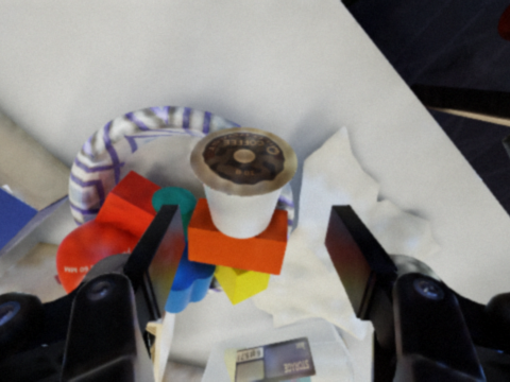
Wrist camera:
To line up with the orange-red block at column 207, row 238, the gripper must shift left.
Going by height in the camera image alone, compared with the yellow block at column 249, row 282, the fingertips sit higher.
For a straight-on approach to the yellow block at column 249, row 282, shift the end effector 0.1 cm left and 6.5 cm down.
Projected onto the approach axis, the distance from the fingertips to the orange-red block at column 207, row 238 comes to 2.0 cm.
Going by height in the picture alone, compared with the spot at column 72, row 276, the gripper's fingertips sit higher.
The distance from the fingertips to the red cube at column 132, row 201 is 8.0 cm.
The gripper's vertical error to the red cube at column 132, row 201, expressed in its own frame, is 1.2 cm down.
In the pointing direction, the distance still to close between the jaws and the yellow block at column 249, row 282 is 1.9 cm.
